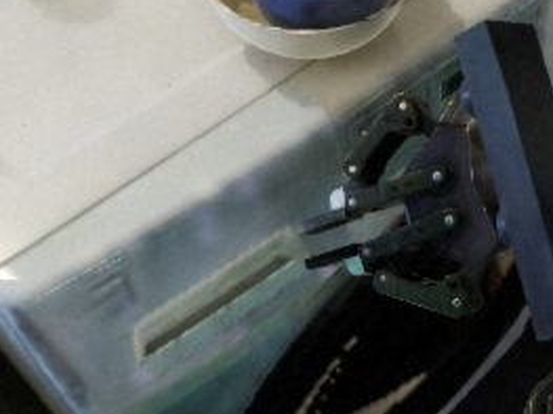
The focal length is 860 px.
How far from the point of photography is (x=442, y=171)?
0.469 metres

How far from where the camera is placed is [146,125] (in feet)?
1.843

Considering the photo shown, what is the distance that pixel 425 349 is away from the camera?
94.2cm

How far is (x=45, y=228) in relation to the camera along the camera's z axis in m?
0.522

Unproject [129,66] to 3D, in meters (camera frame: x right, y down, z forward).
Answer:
(-0.095, -0.093, 0.595)

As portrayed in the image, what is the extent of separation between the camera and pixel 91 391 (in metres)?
0.573

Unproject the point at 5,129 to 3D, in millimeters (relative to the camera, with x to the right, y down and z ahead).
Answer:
(-165, -48, 569)

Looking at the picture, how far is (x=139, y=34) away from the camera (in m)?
0.611

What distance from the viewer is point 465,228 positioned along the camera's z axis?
18.39 inches

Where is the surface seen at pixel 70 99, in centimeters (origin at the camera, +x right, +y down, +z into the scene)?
(-12.9, -6.8, 58.0)

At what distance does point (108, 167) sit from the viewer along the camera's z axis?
54.4 cm

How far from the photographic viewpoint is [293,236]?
615 millimetres
